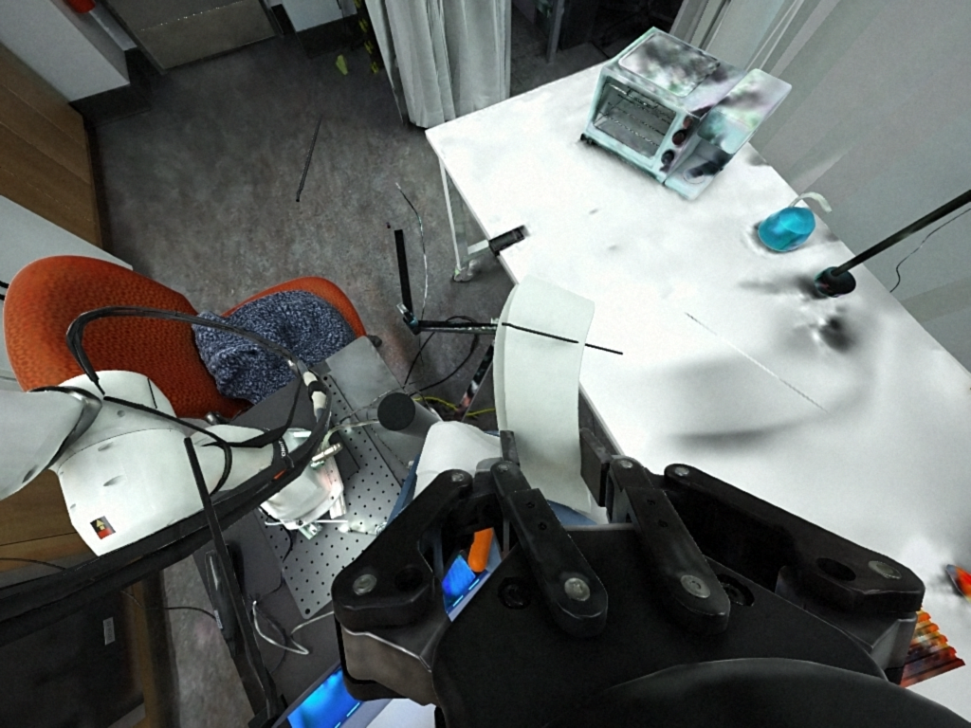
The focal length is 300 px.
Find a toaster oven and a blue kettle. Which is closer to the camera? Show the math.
Toaster oven: pixel (661, 138), depth ≈ 92.8 cm
Blue kettle: pixel (787, 223), depth ≈ 81.3 cm
Compare the depths: 81.3 < 92.8
Closer to the camera: blue kettle
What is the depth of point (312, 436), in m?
0.170
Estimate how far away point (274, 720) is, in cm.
58.5
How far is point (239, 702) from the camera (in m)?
1.186
